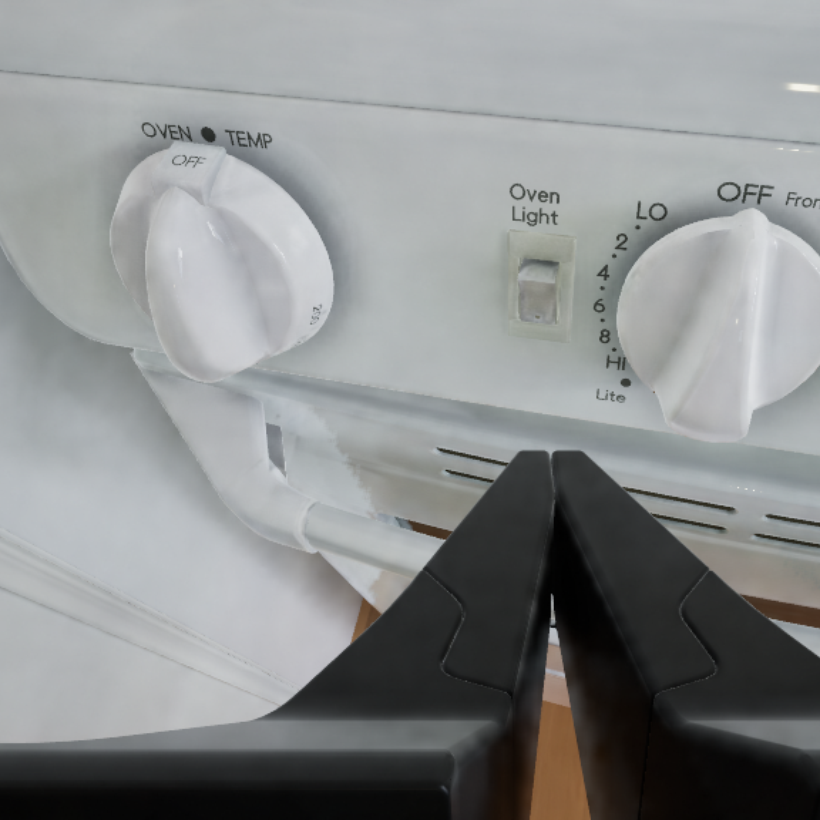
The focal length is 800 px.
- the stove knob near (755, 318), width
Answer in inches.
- 2.0in
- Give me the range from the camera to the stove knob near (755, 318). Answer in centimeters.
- 16.8cm
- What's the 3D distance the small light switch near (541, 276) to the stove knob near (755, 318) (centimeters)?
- 5.6cm
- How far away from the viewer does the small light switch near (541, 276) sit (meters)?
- 0.200m
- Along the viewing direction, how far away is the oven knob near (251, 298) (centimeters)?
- 20.5cm
